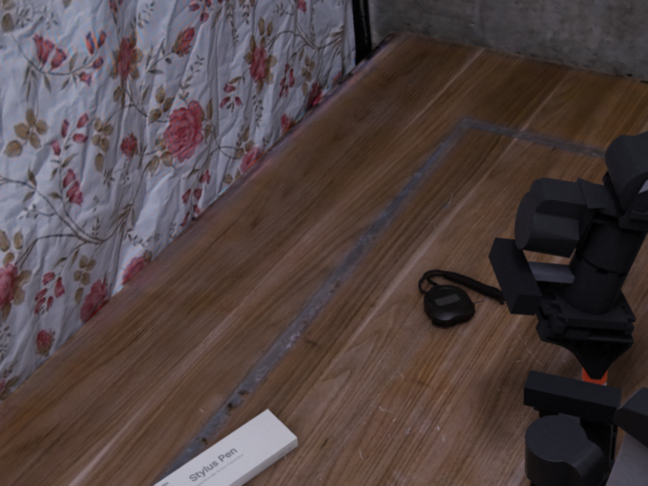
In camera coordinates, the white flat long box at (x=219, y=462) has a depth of 1.22 metres.
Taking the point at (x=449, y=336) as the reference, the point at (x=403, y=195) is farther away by 0.24 metres.
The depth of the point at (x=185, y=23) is 1.47 metres.
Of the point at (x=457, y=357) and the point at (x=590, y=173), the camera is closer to the point at (x=457, y=357).
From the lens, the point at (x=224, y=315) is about 1.44 metres away.
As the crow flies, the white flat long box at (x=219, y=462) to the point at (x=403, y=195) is 0.55 metres.
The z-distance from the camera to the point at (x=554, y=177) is 1.59 metres.
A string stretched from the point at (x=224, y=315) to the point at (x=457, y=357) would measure 0.32 metres.
